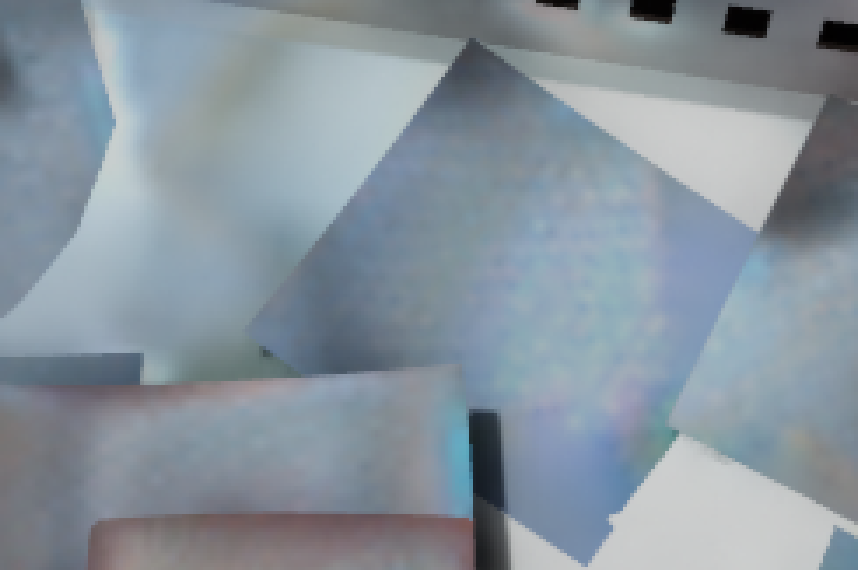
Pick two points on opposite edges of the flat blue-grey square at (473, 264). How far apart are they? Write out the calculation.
True size ≈ 4.7 cm
Edge pixels: (360, 187), (675, 403)
Size in the image = √((675 − 360)² + (403 − 187)²) = 382 px
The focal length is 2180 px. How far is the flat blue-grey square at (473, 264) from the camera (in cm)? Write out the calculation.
Distance from the camera = focal length × true size ÷ size in the image = 2180 × 4.7 ÷ 382 = 26.8 cm
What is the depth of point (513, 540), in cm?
25.8
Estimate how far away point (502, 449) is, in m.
0.26
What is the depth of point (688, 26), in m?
0.28
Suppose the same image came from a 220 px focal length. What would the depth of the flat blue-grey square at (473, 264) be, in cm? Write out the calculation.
Distance from the camera = focal length × true size ÷ size in the image = 220 × 4.7 ÷ 382 = 2.7 cm
